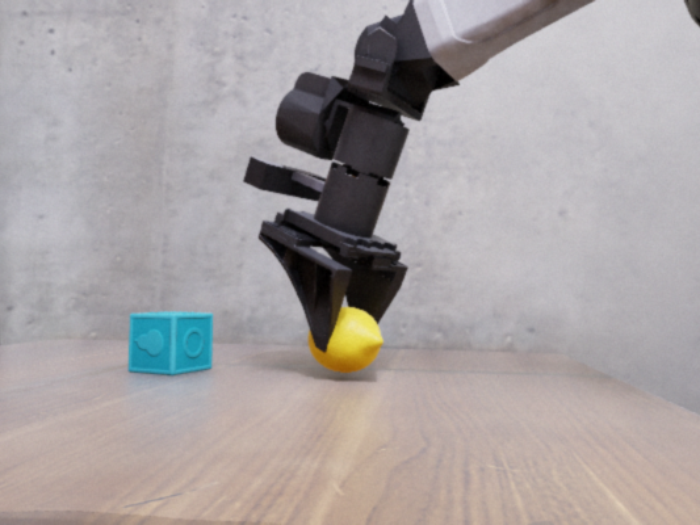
Operator: Please tell me the depth of the teal block located at [177, 345] as seen from the camera.
A. 1116 mm
B. 235 mm
C. 512 mm
Robot: C. 512 mm
Operator: depth of the yellow lemon located at [348, 345]
A. 483 mm
B. 1052 mm
Robot: A. 483 mm
Operator: Checking: how far is the yellow lemon located at [348, 345] from the teal block located at [177, 345]?
A. 256 mm
B. 156 mm
C. 95 mm
D. 420 mm
Robot: B. 156 mm
Operator: Work out whether pixel [32, 142] or pixel [216, 458] is the more distant one.
A. pixel [32, 142]
B. pixel [216, 458]
Robot: A. pixel [32, 142]
Operator: Estimate the distance that separates pixel [276, 271] and pixel [671, 17].
A. 1122 mm
B. 659 mm
Robot: B. 659 mm
Operator: camera to pixel [623, 221] distance pls
A. 1414 mm
B. 2624 mm
C. 411 mm
D. 762 mm
Robot: D. 762 mm
